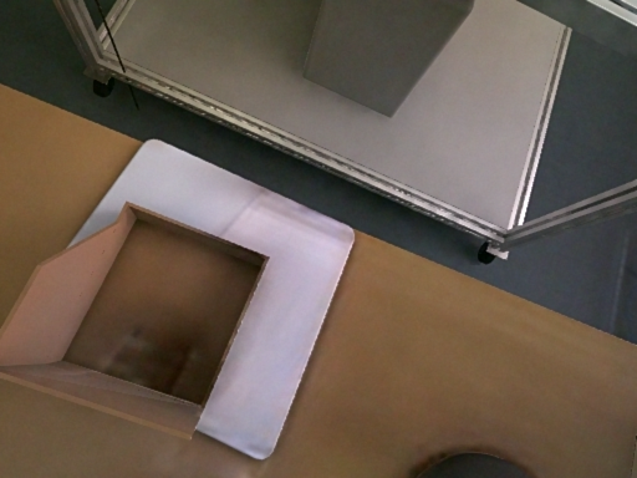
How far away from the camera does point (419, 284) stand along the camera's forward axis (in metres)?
0.47

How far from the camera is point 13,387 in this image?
378 mm

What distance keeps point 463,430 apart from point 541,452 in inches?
3.48

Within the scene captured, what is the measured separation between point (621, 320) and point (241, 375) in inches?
55.56

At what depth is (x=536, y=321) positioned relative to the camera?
488mm

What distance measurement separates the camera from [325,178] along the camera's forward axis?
51.05 inches

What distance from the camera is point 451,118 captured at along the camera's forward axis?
124.9 centimetres

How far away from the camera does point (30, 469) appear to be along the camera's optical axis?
1.204 ft

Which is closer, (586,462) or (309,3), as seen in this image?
(586,462)

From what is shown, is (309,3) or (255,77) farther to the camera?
(309,3)

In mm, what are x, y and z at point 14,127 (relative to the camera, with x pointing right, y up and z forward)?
(-289, 106, 425)

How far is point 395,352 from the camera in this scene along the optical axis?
44.9cm

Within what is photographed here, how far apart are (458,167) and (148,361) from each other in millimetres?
1028

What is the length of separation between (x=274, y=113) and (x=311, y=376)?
85.7 cm

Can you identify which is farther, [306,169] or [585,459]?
[306,169]

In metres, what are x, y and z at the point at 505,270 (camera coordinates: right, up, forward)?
(0.563, -0.095, 1.346)

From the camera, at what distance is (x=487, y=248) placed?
127.9 centimetres
